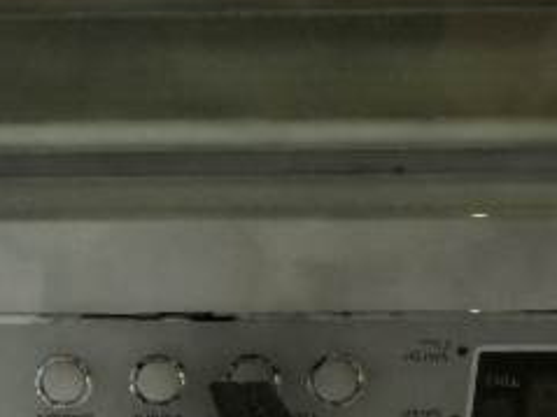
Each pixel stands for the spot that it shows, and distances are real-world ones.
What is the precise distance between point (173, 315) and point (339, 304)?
0.144 ft

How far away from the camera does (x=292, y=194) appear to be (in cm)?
18.6

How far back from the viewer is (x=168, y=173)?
188mm

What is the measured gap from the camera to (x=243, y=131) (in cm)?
17.9

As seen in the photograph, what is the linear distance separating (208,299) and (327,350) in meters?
0.035

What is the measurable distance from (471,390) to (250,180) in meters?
0.082

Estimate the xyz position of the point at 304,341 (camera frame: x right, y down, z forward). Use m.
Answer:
(0.006, 0.036, 0.180)

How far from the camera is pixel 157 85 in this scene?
0.206 metres

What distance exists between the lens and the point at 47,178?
17.9 centimetres

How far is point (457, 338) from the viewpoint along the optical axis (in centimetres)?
19.0

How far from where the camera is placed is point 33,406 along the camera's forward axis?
16.5 cm

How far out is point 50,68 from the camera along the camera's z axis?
8.36 inches

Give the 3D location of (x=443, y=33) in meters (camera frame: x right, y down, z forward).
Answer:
(0.057, -0.063, 0.276)

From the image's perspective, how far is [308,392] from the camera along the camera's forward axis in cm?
18.2

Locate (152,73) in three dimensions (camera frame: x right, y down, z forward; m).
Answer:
(-0.041, -0.044, 0.215)
